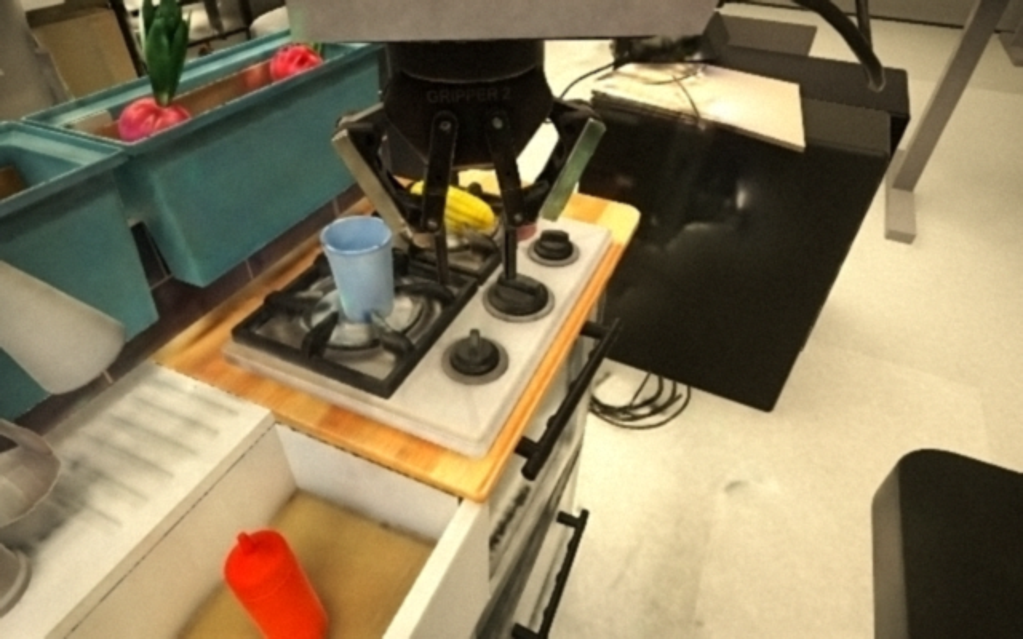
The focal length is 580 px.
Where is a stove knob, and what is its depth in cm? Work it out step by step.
Location: (470, 349)
Edge pixels: (459, 372), (489, 342)
Size in pixels = sqrt((489 - 459)^2 + (372 - 342)^2) = 42 px
Actual size: about 3.1 cm
Depth = focal length * actual size / size in pixels = 580 * 3.1 / 42 = 42.8 cm
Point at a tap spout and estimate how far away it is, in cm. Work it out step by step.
Location: (51, 321)
Edge pixels: (26, 371), (66, 294)
Size in pixels = sqrt((66 - 26)^2 + (371 - 294)^2) = 87 px
Actual size: about 3.5 cm
Depth = focal length * actual size / size in pixels = 580 * 3.5 / 87 = 23.3 cm
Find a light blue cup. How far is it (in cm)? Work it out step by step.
Location: (363, 281)
Edge pixels: (334, 278), (391, 259)
Size in pixels = sqrt((391 - 334)^2 + (278 - 259)^2) = 60 px
Actual size: about 4.2 cm
Depth = focal length * actual size / size in pixels = 580 * 4.2 / 60 = 40.6 cm
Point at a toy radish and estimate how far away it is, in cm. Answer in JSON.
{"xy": [151, 115], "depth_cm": 37.3}
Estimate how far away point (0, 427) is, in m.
0.282
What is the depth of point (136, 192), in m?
0.375
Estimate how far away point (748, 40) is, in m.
1.917
